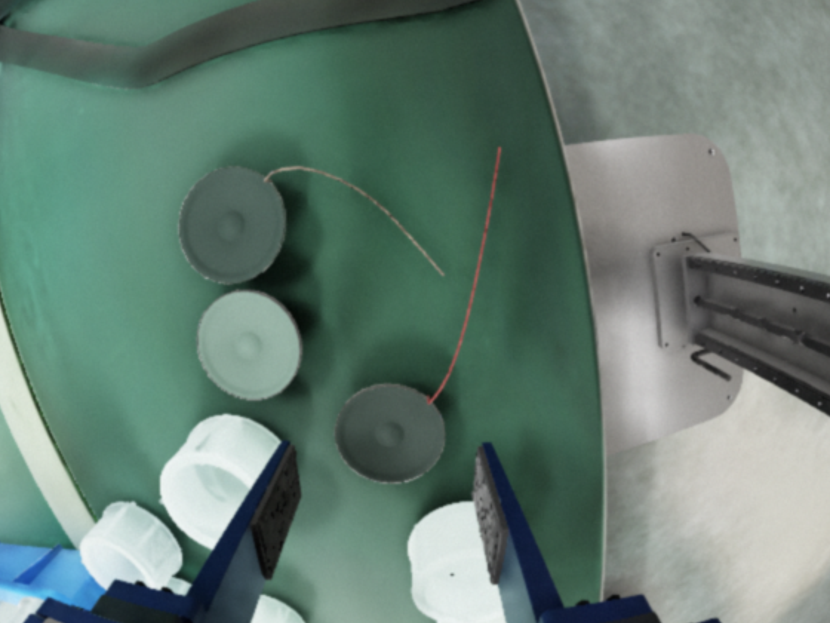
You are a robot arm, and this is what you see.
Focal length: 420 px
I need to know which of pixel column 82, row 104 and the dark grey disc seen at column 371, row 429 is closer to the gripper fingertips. Nearer: the dark grey disc seen at column 371, row 429
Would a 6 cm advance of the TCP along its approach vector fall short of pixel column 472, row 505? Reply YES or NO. NO
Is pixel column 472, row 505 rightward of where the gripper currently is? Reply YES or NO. YES
